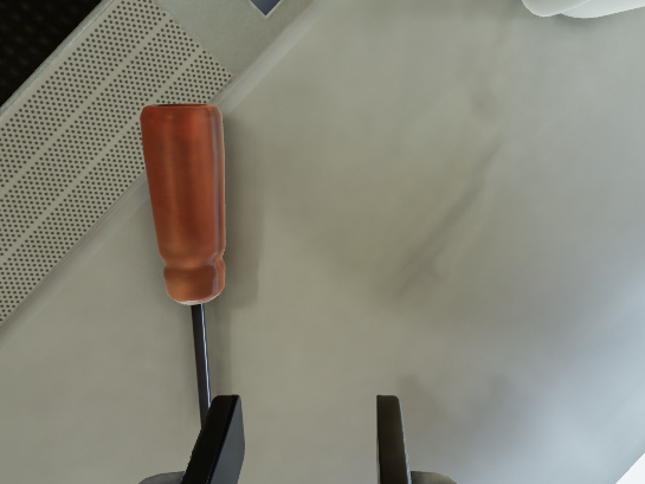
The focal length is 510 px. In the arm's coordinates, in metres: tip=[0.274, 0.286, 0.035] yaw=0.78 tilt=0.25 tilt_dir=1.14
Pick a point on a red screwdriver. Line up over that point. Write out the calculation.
Red screwdriver: at (179, 224)
Going straight down, the gripper lands at: (280, 285)
Error right in the image ≈ -0.042 m
Error up in the image ≈ 0.041 m
Image right, in the arm's axes = (cos(yaw), sin(yaw)) = (cos(0.78), sin(0.78)) = (0.711, 0.703)
Image up, in the arm's axes = (-sin(yaw), cos(yaw)) = (-0.703, 0.711)
Move = error right · image right + error up · image up = -0.042 · (0.711, 0.703) + 0.041 · (-0.703, 0.711) = (-0.059, 0.000) m
New position = tip + move = (0.274, 0.286) + (-0.059, 0.000) = (0.215, 0.286) m
Distance to move = √((-0.059)² + 0.000²) = 0.059 m
Lined up before moving (within 0.02 m)? 0.059 ≥ 0.02, so no
